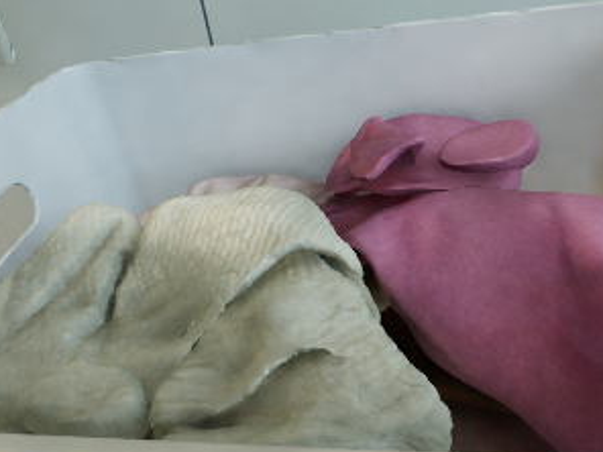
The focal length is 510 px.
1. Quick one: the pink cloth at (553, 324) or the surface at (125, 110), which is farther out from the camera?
the surface at (125, 110)
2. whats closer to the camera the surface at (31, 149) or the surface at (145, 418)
the surface at (145, 418)
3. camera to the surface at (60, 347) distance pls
18.8cm
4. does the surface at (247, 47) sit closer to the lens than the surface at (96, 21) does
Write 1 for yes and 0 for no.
1
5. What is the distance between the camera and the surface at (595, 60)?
32.0cm
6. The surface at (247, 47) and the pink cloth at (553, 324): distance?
24.6cm
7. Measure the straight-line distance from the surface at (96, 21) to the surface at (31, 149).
71.3cm
